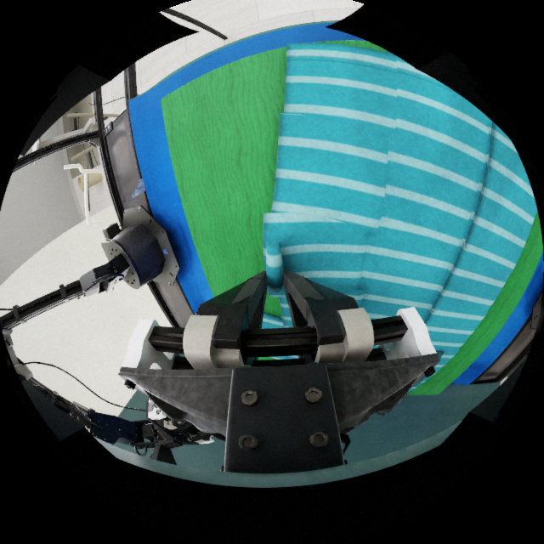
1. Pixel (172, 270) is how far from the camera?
39.2 cm
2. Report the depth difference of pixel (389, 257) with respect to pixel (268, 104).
3.3 cm
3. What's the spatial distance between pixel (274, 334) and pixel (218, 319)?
2.6 cm
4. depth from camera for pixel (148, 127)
24.1 cm
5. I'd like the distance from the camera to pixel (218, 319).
8.1 cm
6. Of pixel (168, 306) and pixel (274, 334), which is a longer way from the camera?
Pixel (168, 306)
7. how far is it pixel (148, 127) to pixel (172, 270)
30.8 cm
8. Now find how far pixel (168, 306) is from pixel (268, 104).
65.0 cm
